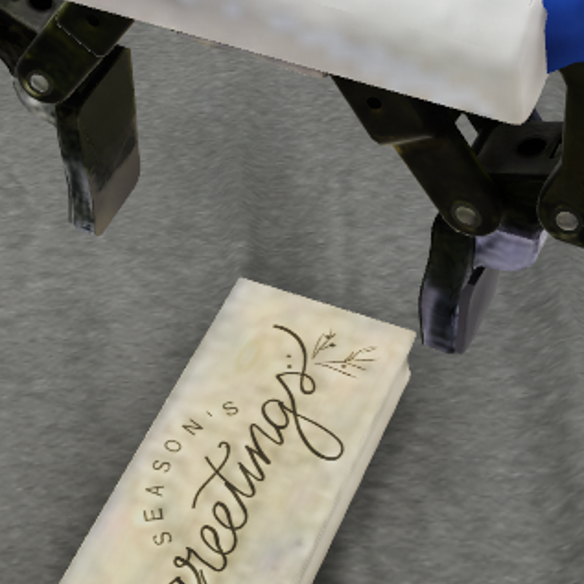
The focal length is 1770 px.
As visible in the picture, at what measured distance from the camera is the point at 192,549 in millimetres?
418

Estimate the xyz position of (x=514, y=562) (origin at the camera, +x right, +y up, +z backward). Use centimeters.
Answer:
(5.6, -6.9, -45.4)

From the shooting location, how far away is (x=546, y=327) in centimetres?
50.6

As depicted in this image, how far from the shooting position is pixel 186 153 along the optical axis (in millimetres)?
554

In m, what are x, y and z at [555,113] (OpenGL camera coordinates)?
(0.083, 0.056, -0.567)

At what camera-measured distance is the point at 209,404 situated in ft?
1.474

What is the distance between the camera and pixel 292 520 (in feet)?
1.396

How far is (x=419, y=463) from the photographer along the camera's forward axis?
0.472 meters

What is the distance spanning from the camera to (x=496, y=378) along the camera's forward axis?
49.6 centimetres

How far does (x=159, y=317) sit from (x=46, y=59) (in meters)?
0.171

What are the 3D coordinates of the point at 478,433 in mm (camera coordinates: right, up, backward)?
(50, -38, -482)

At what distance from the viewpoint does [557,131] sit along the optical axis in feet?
1.064

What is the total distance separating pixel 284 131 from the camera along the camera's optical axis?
22.16 inches
